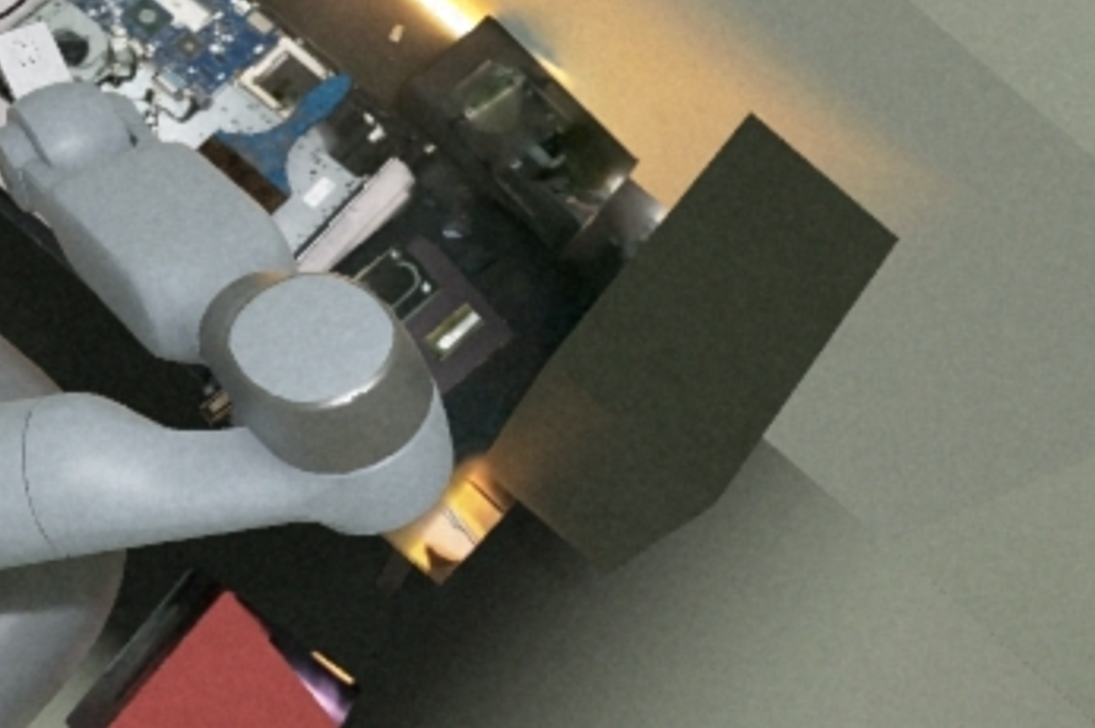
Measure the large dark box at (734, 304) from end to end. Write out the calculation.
Actual size ≈ 42.5 cm
Opposite edges: (553, 528), (832, 183)
Size in the image = √((832 - 553)² + (528 - 183)²) = 444 px
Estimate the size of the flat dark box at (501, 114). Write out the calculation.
Actual size ≈ 24.6 cm
Opposite edges: (441, 54), (599, 212)
Size in the image = √((599 - 441)² + (212 - 54)²) = 223 px
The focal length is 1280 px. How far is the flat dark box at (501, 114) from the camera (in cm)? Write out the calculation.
Distance = focal length · actual size / size in the image = 1280 · 24.6 / 223 = 141.2 cm
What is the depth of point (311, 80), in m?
1.376
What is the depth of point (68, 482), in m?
0.643
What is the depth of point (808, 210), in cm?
108.9
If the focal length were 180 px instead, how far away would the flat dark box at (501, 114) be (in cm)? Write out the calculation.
Distance = focal length · actual size / size in the image = 180 · 24.6 / 223 = 19.9 cm
